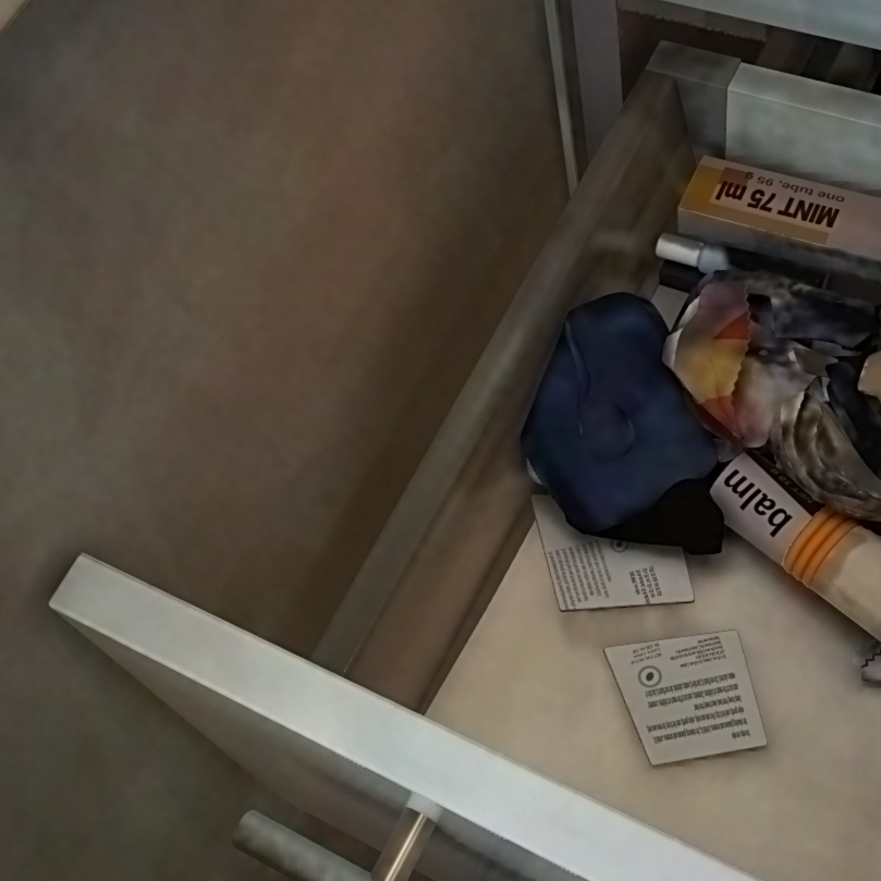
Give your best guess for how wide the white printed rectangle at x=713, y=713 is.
Probably around 50 mm.
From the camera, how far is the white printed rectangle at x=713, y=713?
Looks like 507 mm.
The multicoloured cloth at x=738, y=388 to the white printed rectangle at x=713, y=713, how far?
My estimate is 131 mm.
